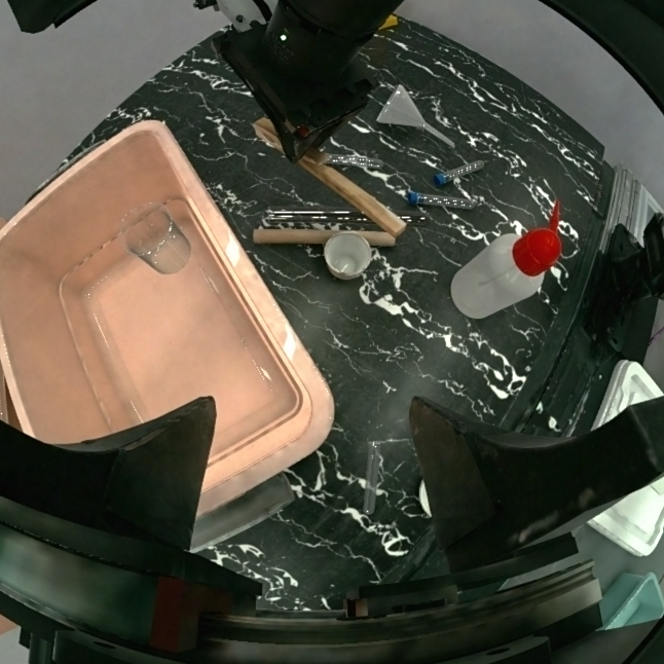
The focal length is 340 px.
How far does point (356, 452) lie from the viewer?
0.327m

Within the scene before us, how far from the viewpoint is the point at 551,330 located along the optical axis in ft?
1.211

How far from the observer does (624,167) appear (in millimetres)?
429

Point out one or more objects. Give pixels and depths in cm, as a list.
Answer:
- translucent plastic funnel (403, 112): 35.6 cm
- light wooden bar (343, 189): 25.5 cm
- long clear glass tube (325, 214): 34.7 cm
- clear glass beaker (158, 233): 33.1 cm
- small white crucible (345, 248): 34.9 cm
- white wash bottle (505, 288): 26.2 cm

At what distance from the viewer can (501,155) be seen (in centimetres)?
39.9

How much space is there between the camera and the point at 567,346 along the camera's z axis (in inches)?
14.18

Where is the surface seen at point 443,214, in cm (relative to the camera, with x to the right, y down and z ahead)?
(13.4, -13.8, 37.5)

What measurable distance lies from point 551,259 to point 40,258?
0.460 m

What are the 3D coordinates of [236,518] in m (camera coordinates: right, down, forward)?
(-0.061, 0.125, 0.198)

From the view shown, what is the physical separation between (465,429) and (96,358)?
1.166 feet

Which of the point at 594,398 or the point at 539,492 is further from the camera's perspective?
the point at 594,398

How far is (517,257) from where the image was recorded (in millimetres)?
242

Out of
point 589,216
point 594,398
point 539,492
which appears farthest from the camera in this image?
point 589,216

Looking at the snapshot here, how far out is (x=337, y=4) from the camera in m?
0.101

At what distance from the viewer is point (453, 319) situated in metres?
0.355

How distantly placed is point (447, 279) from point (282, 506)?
0.286 metres

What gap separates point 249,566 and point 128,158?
421 millimetres

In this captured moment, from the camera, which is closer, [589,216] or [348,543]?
[348,543]
